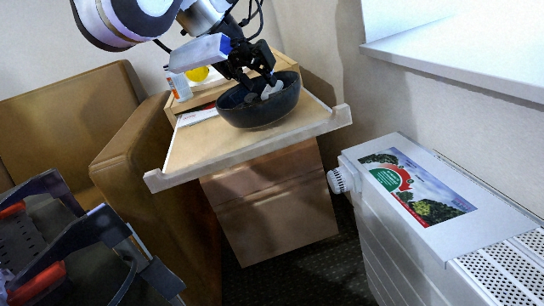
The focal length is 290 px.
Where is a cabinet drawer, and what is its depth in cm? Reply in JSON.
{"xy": [279, 212], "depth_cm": 100.8}
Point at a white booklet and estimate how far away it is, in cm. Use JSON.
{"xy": [209, 111], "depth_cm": 78.2}
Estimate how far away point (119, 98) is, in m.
1.162
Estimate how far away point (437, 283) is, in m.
0.378
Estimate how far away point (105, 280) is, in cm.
27.8
